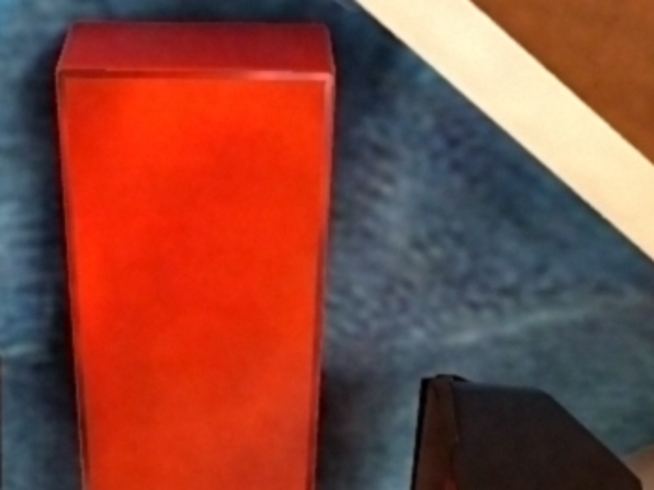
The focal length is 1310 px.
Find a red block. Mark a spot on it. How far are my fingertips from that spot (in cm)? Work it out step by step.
Where the fingertips would meet: pixel (206, 420), depth ≈ 15.9 cm
Red block: pixel (233, 291), depth ≈ 14.4 cm
Ahead = object depth − fingertip depth = 14.4 − 15.9 = -1.5 cm
Right of the fingertips ≈ 0.3 cm
Down from the fingertips ≈ -1.6 cm
Straight-line distance = √(ahead² + right² + down²) = √((-1.5)² + 0.3² + (-1.6)²) = 2.2 cm
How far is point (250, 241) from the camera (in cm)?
14.1
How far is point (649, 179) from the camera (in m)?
0.113
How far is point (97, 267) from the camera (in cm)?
14.3
